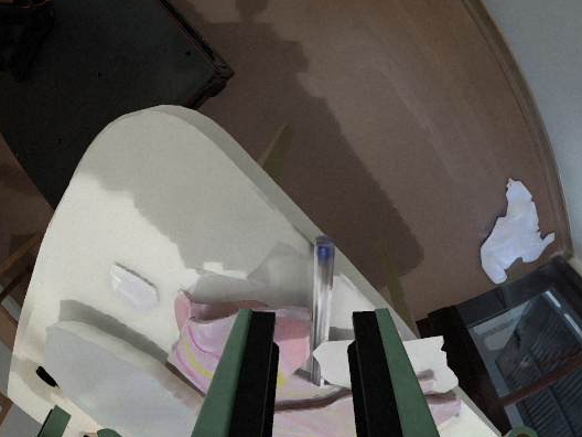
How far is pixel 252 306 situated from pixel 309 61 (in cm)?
76.0

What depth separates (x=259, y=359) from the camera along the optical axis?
74 millimetres

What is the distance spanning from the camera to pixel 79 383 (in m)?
0.14

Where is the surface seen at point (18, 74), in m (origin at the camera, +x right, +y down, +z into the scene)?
(-0.629, -0.325, 0.399)

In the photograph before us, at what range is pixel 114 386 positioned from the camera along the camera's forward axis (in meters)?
0.14

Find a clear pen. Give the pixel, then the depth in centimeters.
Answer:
[323, 316], 13.0 centimeters

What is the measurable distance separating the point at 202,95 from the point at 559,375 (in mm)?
1326

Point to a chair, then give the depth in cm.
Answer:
(7, 329), 76.2 cm

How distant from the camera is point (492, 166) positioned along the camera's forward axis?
809 mm

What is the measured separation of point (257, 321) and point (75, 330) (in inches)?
5.62

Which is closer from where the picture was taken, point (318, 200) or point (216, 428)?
point (216, 428)

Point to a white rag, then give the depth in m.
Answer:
(523, 244), 0.899 m

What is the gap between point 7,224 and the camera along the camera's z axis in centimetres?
107.4

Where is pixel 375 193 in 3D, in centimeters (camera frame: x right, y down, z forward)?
(26.5, -7.9, 88.9)

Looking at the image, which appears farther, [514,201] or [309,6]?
[514,201]

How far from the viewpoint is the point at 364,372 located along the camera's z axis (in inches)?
2.69

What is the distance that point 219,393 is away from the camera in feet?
0.21

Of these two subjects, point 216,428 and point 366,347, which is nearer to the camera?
point 216,428

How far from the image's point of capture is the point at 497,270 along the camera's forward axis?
974 millimetres

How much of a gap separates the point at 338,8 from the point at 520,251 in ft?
3.62
